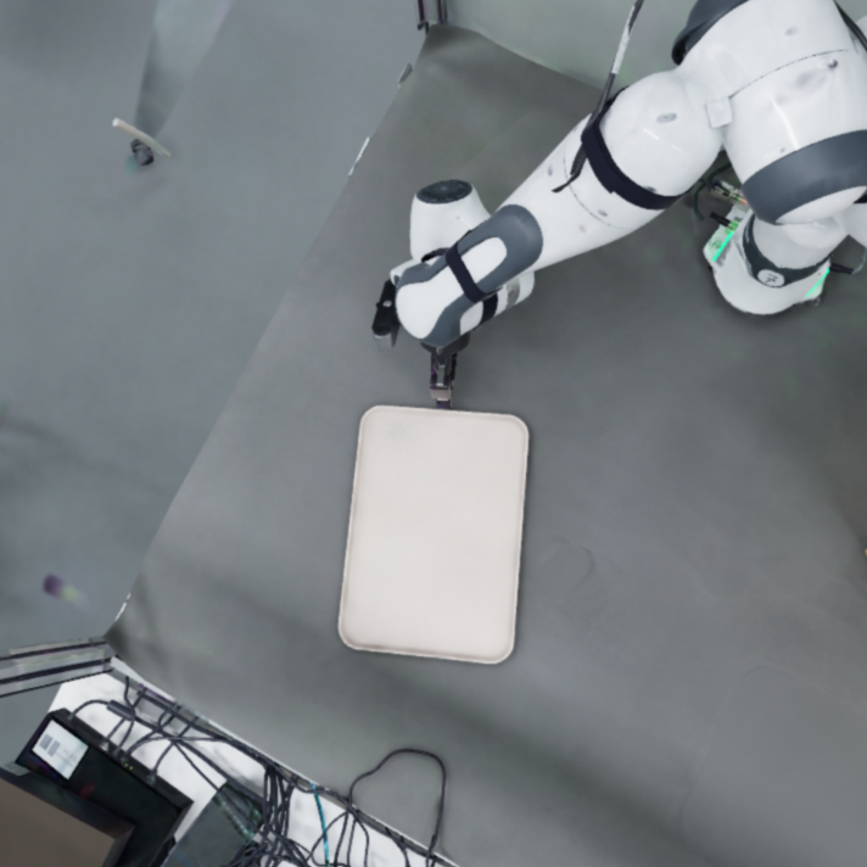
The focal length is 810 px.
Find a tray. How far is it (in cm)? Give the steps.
Pixel: (468, 497)
Endpoints: (424, 656), (443, 410)
Span in pixels = sqrt((443 - 424)**2 + (656 - 410)**2) = 247 px
Real span ~ 37.9 cm
Depth = focal length * real span / span in pixels = 810 * 37.9 / 247 = 124.3 cm
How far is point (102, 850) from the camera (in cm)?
111.6
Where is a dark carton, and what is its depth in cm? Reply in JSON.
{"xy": [31, 827], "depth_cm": 113.1}
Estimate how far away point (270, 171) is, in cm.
219.6
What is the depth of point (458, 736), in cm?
119.5
